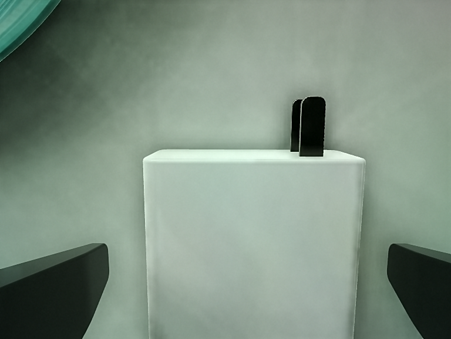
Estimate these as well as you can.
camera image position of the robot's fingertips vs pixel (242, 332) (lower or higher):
higher
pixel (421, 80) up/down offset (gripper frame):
5.3 cm up
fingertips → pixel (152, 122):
5.3 cm
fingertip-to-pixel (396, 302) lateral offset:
5.4 cm to the right
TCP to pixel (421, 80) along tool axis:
1.9 cm
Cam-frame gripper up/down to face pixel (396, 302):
down
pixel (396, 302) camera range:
11.8 cm
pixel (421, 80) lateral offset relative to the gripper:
5.6 cm to the right
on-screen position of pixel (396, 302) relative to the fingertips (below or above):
below
